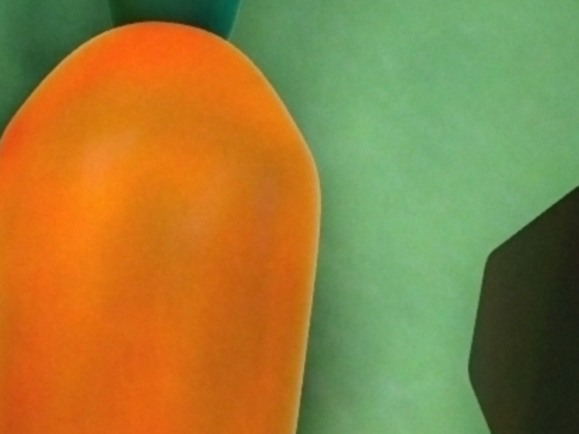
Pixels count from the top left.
Question: Determine the lateral and vertical displacement of the end effector required to align it with pixel (373, 122) in the gripper's own frame.
Options: right 0.9 inches, then up 0.1 inches | left 0.9 inches, then up 0.1 inches
Answer: right 0.9 inches, then up 0.1 inches

Question: What advance is still needed to bring the fingertips level with pixel (454, 229)?
Options: 1.0 inches | 2.6 inches | 1.6 inches
Answer: 1.0 inches

Question: Side of pixel (454, 229) with respect to the end effector: left or right?
Options: left | right
Answer: right

Question: From where this photo was taken, how far away is pixel (373, 122)?
Options: 4.3 inches | 2.0 inches
Answer: 4.3 inches

